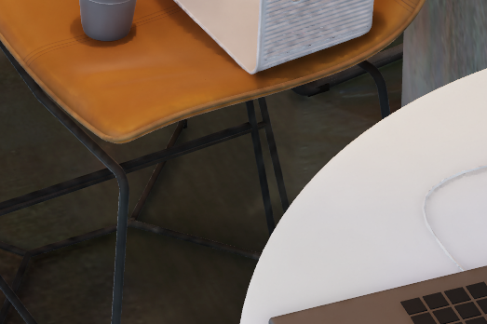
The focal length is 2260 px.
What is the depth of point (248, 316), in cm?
175.8
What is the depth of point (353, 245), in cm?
182.6
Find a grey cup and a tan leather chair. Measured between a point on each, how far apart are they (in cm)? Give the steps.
Grey cup: at (98, 8), depth ≈ 266.8 cm
Tan leather chair: at (30, 1), depth ≈ 276.4 cm
Offset in the image plane ≈ 8.1 cm
Depth offset = 276.4 - 266.8 = 9.6 cm
Distance = sqrt(offset in the image plane^2 + depth offset^2) = sqrt(8.1^2 + 9.6^2) = 12.6 cm
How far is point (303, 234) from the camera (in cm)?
184.0
